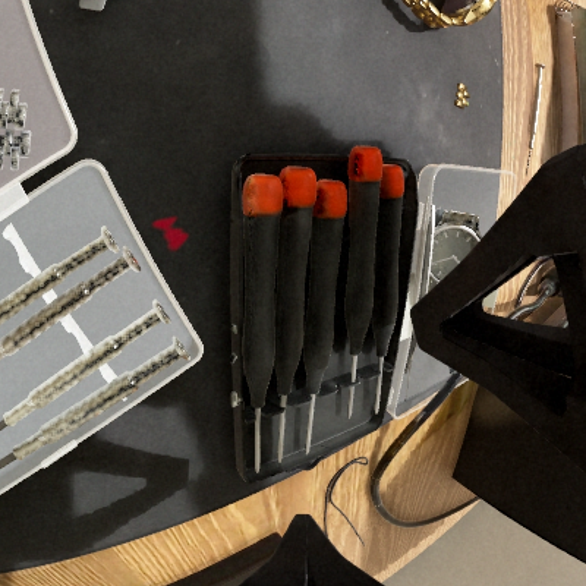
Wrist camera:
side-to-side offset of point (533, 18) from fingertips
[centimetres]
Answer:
Right by 15 cm
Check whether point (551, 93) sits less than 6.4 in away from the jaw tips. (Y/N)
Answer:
N
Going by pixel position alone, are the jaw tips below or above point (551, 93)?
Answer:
Below
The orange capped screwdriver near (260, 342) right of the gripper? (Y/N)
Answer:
N
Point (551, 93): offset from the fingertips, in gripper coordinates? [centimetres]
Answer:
Right by 18 cm, up by 19 cm and forward by 12 cm
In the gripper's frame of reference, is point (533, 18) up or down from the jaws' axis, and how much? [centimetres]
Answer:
Up by 23 cm
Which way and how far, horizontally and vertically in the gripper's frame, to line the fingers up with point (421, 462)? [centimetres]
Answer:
Right by 9 cm and down by 7 cm
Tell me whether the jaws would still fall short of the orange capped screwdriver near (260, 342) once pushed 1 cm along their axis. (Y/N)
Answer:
Y
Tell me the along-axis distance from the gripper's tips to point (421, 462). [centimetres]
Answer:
Approximately 14 cm
